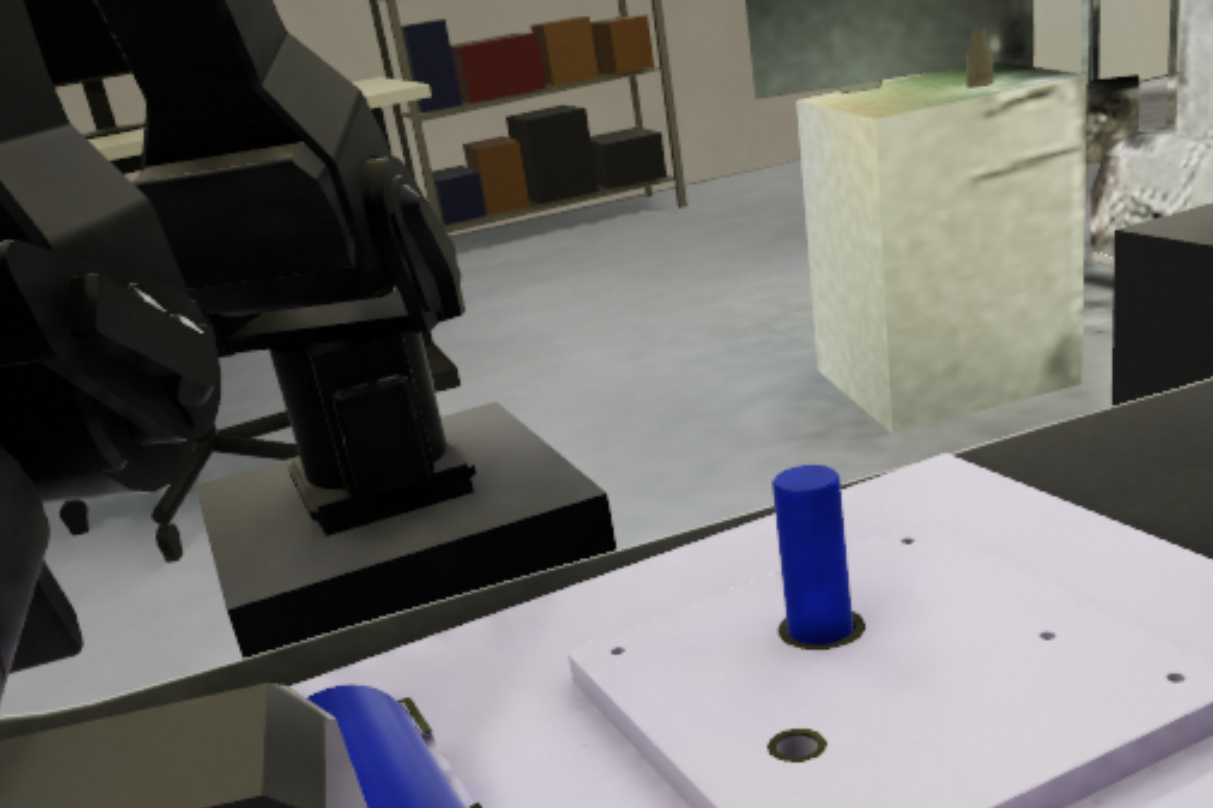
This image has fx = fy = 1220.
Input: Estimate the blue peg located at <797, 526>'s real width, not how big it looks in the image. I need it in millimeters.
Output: Close to 15 mm.
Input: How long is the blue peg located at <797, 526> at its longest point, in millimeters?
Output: close to 44 mm
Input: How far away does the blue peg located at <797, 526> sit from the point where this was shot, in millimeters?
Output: Somewhere near 282 mm.
